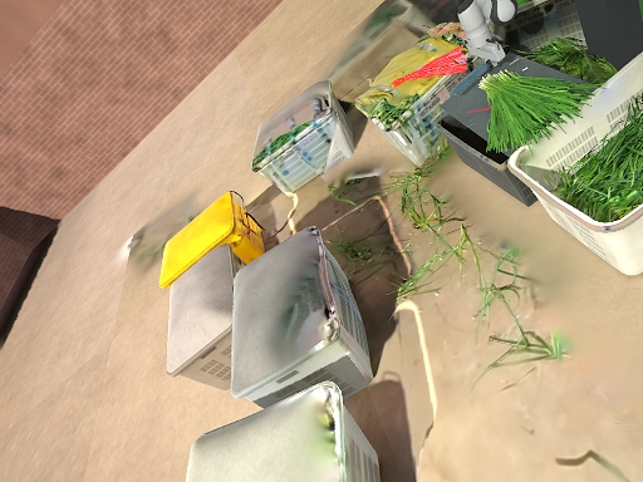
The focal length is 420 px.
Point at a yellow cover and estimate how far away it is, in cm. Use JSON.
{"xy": [192, 247], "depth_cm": 253.0}
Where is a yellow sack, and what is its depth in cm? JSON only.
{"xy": [401, 67], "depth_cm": 218.0}
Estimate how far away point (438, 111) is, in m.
2.09
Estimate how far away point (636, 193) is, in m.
1.28
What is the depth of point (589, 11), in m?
1.69
